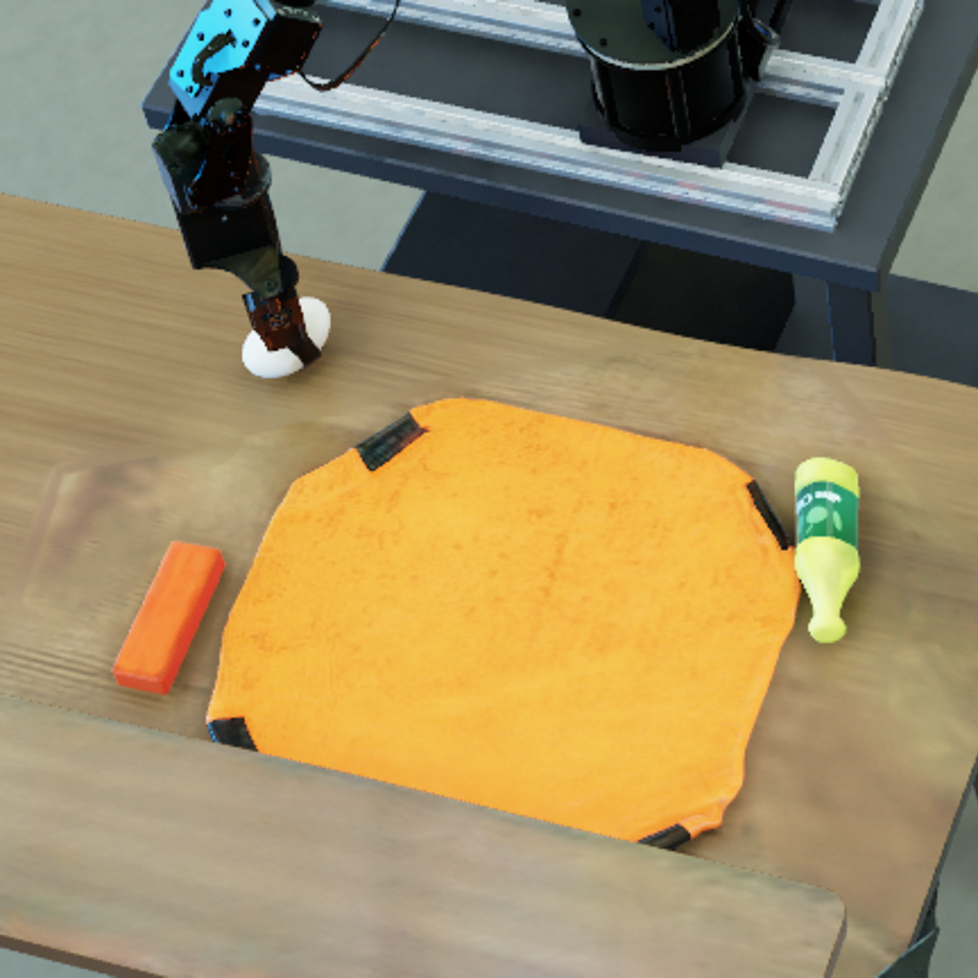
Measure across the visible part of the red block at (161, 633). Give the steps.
Actual span ~ 8.8 cm
Edge pixels: (136, 688), (202, 545)
Span in the image = sqrt((202 - 136)**2 + (688 - 545)**2) = 157 px
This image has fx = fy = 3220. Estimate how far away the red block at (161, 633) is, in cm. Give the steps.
Depth = focal length * actual span / span in the image = 3220 * 8.8 / 157 = 180.5 cm
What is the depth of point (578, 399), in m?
1.800
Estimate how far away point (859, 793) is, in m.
1.638
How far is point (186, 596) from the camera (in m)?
1.718
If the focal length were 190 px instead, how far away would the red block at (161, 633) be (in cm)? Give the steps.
Depth = focal length * actual span / span in the image = 190 * 8.8 / 157 = 10.6 cm
